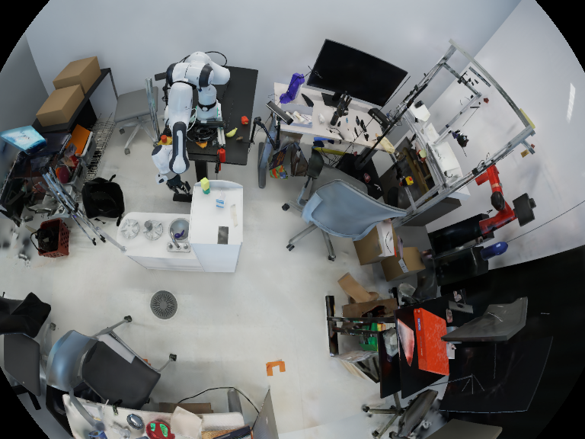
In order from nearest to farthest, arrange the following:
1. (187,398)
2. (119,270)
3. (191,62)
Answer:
1. (191,62)
2. (187,398)
3. (119,270)

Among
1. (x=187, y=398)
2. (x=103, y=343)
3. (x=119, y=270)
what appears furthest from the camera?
(x=119, y=270)

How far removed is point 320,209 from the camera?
1473 millimetres

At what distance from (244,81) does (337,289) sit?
6.681 feet

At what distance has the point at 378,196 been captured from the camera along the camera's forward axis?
216.4 centimetres

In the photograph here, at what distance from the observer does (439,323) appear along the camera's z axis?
3.054ft

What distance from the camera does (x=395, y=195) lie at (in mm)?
1529

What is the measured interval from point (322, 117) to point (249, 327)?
167.1 centimetres

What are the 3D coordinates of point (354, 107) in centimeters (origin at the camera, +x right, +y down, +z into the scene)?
(54.6, -98.7, 176.3)

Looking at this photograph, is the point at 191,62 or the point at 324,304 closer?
the point at 191,62

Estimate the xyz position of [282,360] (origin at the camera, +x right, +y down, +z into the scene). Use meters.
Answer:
(-0.082, 1.118, 1.554)

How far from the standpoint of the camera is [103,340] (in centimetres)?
75.3

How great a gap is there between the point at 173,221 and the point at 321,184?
42.99 inches

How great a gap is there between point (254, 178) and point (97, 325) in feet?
6.53

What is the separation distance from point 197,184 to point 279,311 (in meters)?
1.19

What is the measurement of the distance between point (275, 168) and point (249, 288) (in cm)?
106.6

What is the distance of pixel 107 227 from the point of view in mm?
1524

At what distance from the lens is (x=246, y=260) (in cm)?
181.1

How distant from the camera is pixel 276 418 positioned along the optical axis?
1.32 metres

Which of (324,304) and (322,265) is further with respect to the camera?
(322,265)

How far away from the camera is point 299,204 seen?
1669mm

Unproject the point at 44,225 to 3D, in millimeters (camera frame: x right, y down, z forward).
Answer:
(-2230, 51, 1136)

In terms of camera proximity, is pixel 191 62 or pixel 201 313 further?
pixel 201 313
